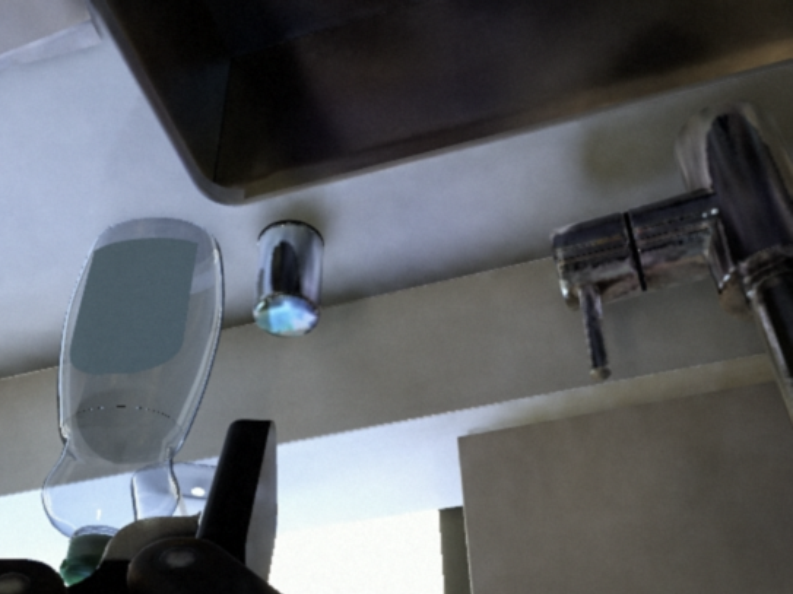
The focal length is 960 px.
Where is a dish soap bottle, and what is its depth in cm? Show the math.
Position in the image: (139, 266)
Edge pixels: (58, 367), (202, 396)
Apparent span = √((202 - 58)² + (396 - 367)²) = 147 px
Actual span ≈ 7.9 cm
Depth = focal length · actual span / apparent span = 960 · 7.9 / 147 = 51.6 cm
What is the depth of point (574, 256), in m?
0.49
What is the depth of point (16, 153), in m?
0.54
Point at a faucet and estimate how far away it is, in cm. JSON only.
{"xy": [735, 244], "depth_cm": 44.7}
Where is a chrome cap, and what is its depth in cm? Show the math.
Position in the image: (285, 263)
Edge pixels: (285, 338), (291, 220)
Apparent span = √((291 - 285)² + (338 - 220)²) = 118 px
Actual span ≈ 7.1 cm
Depth = focal length · actual span / apparent span = 960 · 7.1 / 118 = 57.8 cm
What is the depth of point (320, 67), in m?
0.63
